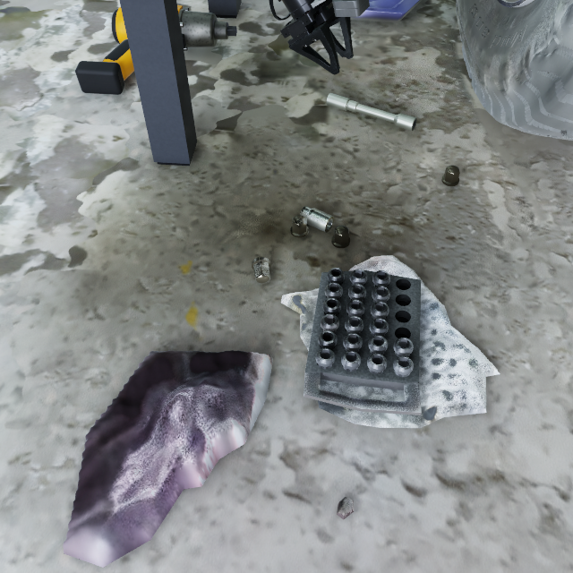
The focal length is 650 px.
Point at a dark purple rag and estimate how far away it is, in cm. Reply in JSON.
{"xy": [212, 399], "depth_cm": 67.4}
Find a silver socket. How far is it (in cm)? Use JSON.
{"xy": [320, 217], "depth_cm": 87.8}
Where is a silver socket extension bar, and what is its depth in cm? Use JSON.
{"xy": [400, 121], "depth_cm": 102.9}
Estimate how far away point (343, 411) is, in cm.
70.8
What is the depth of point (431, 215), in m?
0.912
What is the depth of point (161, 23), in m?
0.816
